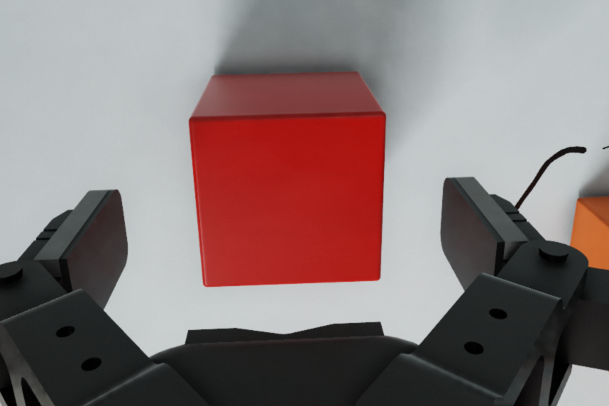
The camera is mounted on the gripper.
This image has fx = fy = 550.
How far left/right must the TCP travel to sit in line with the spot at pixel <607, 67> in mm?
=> 112 right
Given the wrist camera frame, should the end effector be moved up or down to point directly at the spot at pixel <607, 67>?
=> up
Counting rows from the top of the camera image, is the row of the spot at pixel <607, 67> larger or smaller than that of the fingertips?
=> smaller
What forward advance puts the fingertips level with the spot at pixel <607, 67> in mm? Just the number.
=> 44
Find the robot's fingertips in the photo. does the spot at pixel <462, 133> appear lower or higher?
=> higher
